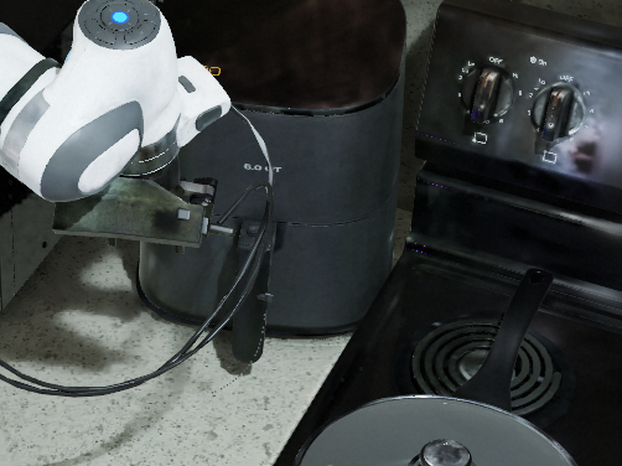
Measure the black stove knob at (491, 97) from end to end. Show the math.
Real size ≈ 5.4 cm
Opposite edges: (478, 65), (499, 116)
Apparent size = √((499 - 478)² + (116 - 65)²) = 55 px
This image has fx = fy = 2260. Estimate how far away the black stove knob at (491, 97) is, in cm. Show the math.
Distance from the camera = focal length · real size / apparent size = 2260 · 5.4 / 55 = 221.9 cm
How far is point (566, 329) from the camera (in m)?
2.31
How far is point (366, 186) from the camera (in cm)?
225.5
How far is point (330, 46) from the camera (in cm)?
227.0
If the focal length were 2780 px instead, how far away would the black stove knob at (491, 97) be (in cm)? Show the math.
Distance from the camera = focal length · real size / apparent size = 2780 · 5.4 / 55 = 272.9 cm
